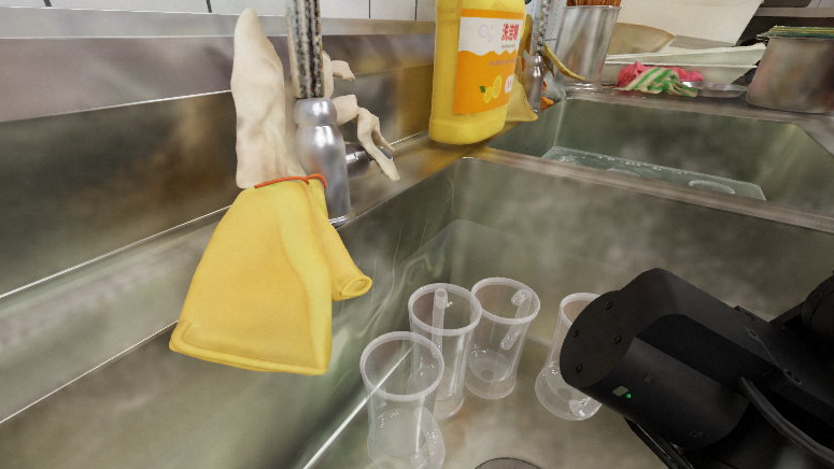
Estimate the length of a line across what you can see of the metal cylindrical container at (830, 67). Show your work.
Actual size ≈ 13.7 cm
Opposite edges: (830, 111), (831, 38)
Size in pixels = sqrt((831 - 830)^2 + (111 - 38)^2) = 73 px
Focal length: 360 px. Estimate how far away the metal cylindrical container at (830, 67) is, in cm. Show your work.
Depth = focal length * actual size / size in pixels = 360 * 13.7 / 73 = 67.6 cm
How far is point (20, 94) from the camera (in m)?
0.191
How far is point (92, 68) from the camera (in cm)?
21.7
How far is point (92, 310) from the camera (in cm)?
21.0
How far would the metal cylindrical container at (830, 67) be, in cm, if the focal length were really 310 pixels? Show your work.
Depth = focal length * actual size / size in pixels = 310 * 13.7 / 73 = 58.2 cm
